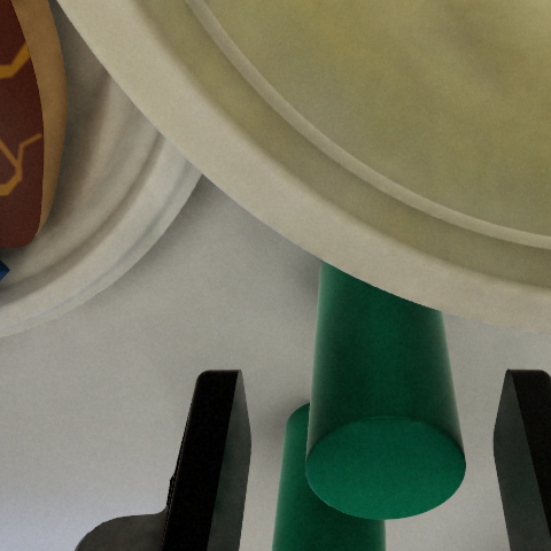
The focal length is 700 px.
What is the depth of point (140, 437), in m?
0.205
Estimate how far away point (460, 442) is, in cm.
12.1
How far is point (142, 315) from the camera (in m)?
0.177
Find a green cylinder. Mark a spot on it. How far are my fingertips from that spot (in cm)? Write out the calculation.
Where the fingertips would meet: at (374, 398), depth ≈ 12.5 cm
Green cylinder: at (398, 372), depth ≈ 12.3 cm
Forward = object depth - fingertip depth = 12.3 - 12.5 = -0.2 cm
Right of the fingertips ≈ 0.4 cm
Down from the fingertips ≈ -0.5 cm
Straight-line distance = √(forward² + right² + down²) = √((-0.2)² + 0.4² + (-0.5)²) = 0.7 cm
